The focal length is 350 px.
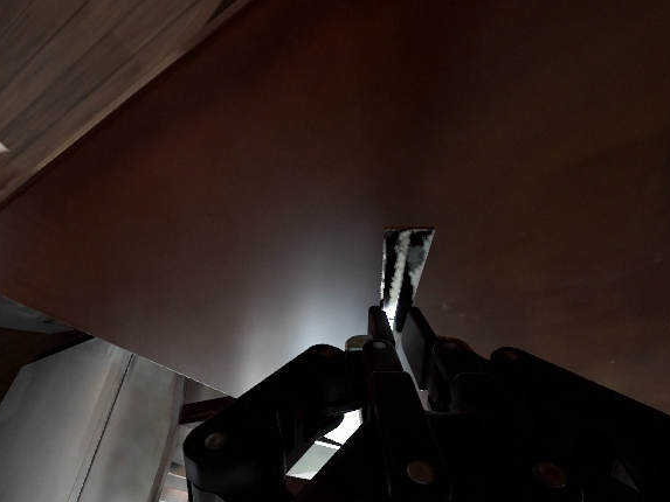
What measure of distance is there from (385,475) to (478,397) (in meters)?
0.033

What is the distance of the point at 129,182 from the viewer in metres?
0.145

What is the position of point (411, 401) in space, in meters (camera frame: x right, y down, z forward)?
(0.019, 0.038, 0.089)

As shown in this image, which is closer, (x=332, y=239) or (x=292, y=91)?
(x=292, y=91)

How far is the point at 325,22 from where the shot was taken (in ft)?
0.344

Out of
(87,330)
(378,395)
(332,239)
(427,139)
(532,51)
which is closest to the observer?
(378,395)

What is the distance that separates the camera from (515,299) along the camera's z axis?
216 millimetres

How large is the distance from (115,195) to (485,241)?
0.567 feet

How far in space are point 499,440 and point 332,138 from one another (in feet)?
0.352

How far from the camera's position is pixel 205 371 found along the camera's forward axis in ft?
0.946

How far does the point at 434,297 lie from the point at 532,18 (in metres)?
0.144

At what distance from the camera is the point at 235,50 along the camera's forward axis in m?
0.109

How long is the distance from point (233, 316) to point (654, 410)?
199mm

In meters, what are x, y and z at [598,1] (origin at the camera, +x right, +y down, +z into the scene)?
(0.074, -0.071, 0.103)

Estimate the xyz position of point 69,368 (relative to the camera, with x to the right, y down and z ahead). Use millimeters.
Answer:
(-1218, 539, 1566)

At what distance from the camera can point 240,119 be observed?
126 mm

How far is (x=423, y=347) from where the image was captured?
0.442 ft

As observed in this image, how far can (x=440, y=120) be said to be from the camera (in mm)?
129

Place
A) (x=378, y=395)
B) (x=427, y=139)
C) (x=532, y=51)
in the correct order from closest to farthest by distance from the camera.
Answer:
(x=378, y=395)
(x=532, y=51)
(x=427, y=139)

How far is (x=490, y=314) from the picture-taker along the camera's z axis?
0.751 ft

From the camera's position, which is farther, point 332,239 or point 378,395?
point 332,239

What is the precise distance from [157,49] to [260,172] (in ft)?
2.816
